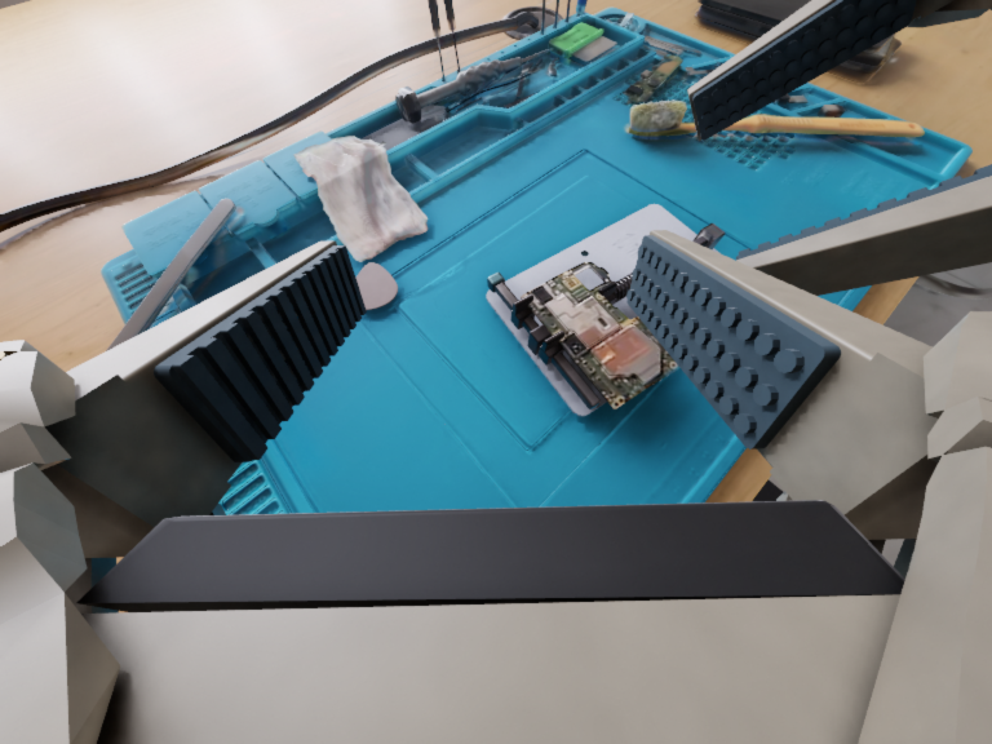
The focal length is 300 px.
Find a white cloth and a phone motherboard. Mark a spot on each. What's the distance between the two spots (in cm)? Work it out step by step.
White cloth: at (364, 220), depth: about 17.4 cm
Phone motherboard: at (571, 308), depth: about 13.2 cm
Gap across the image: about 12.5 cm
Depth gap = 17.4 - 13.2 = 4.2 cm
Distance = sqrt(gap across the image^2 + depth gap^2) = sqrt(12.5^2 + 4.2^2) = 13.2 cm
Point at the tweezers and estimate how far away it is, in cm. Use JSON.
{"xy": [190, 247], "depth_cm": 15.5}
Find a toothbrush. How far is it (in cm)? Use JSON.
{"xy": [798, 123], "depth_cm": 20.0}
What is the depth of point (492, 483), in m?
0.124
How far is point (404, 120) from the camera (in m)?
0.217
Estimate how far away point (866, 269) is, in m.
0.074
